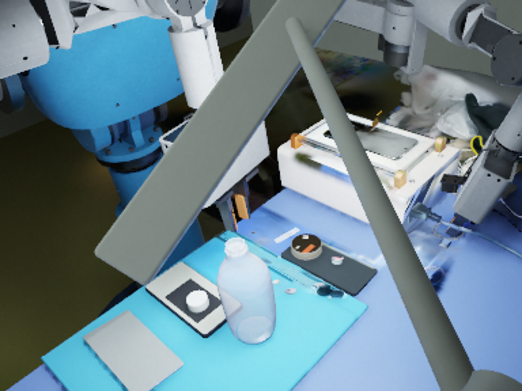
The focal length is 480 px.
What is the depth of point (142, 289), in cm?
74.1
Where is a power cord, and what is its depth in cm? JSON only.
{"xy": [416, 212], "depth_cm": 76.1}
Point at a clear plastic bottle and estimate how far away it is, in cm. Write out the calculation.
Position in the image: (246, 322)
Edge pixels: (218, 296), (272, 285)
Span in the image = √((272 - 218)² + (296 - 285)²) = 55 px
Physical span ≈ 6.7 cm
Depth = focal length × physical span / span in the image = 480 × 6.7 / 55 = 58.5 cm
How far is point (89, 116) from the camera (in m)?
0.685
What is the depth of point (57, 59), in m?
0.580
